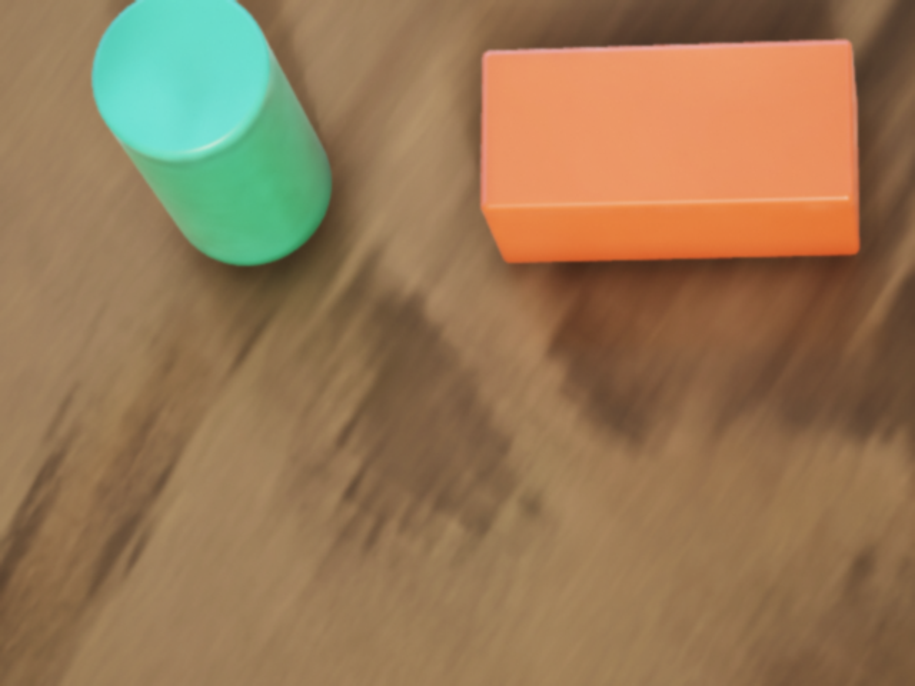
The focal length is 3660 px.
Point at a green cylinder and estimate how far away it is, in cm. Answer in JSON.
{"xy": [190, 130], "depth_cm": 57.0}
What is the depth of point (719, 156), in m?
0.589
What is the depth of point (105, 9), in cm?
64.5
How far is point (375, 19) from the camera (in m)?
0.638
